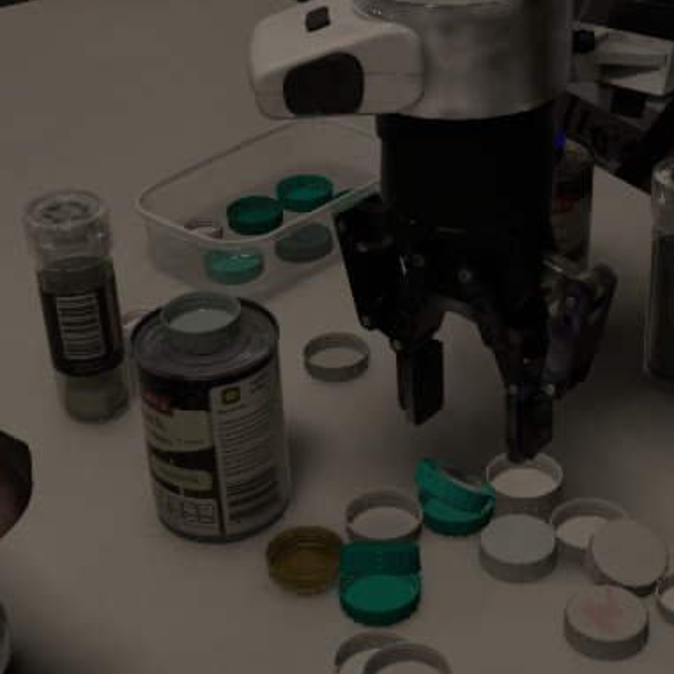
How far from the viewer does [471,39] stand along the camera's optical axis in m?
0.55

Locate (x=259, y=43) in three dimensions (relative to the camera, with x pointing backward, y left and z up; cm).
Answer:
(-59.4, 3.1, 11.8)

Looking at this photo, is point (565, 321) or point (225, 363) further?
point (225, 363)

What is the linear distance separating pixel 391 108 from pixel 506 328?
124mm

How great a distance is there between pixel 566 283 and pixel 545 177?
1.76 inches

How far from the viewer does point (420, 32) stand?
0.56m

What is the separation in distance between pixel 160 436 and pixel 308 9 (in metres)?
0.24

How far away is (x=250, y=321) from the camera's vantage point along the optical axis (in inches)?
29.94

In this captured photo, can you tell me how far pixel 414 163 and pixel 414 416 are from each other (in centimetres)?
15.3

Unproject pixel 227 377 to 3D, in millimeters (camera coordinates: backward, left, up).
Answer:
(-718, 53, -20)

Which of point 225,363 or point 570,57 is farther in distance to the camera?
point 225,363

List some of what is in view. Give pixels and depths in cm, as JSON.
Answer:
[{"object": "small jar", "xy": [78, 243], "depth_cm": 80.2}]

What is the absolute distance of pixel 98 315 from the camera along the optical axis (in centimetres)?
83.1

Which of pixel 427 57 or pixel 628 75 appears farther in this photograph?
pixel 628 75

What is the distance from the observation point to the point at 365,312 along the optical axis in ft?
2.27

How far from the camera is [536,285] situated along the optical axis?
25.07 inches

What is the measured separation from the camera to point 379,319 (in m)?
0.69

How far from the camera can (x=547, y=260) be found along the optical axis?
0.61 metres
